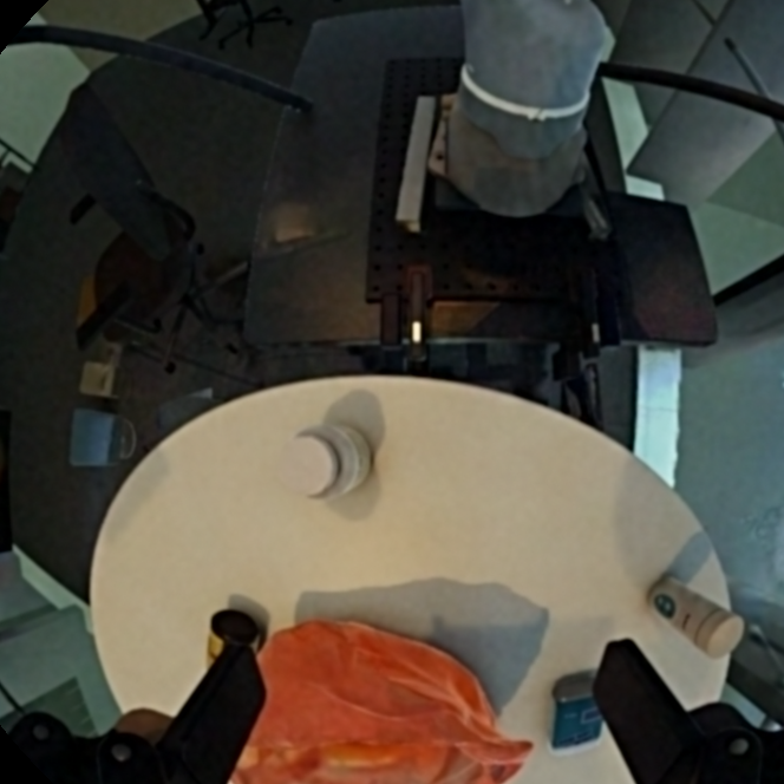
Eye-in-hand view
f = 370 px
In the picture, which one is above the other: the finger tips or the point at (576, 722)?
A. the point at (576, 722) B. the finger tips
B.
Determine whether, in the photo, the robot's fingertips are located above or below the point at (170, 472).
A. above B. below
B.
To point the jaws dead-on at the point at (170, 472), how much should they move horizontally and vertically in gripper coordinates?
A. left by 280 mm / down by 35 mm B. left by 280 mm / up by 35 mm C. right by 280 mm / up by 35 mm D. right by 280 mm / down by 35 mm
A.
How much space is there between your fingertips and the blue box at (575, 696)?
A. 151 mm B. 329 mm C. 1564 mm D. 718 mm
B.
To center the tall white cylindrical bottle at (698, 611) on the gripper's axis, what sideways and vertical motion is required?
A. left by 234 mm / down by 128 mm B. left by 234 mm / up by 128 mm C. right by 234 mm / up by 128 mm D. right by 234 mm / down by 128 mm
D.
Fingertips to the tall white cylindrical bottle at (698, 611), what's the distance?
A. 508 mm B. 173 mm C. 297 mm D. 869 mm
C.
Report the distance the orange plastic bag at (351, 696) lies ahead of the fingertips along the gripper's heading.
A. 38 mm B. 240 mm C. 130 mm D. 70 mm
C.
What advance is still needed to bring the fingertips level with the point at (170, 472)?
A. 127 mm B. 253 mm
B.
